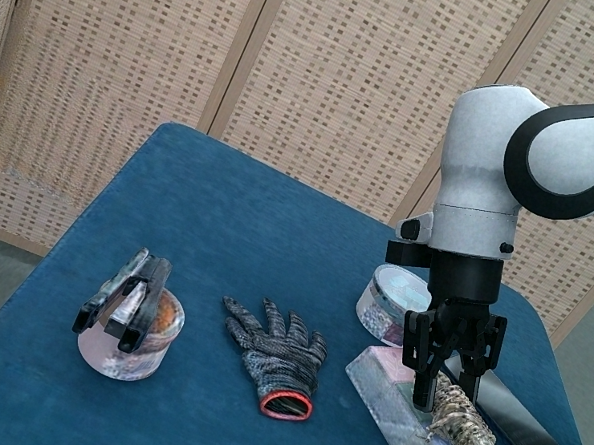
camera-to-black stapler @ 141,277 distance ... 68 cm
closer one (the gray knitted glove @ 284,385, the clear round tub @ 380,319) ... the gray knitted glove
camera range to the spot at pixel 563,3 ... 145 cm
depth difference (the spot at pixel 119,17 farther than the spot at pixel 265,390) ... 80 cm
sensor-to-spot at pixel 301,145 distance ... 167 cm
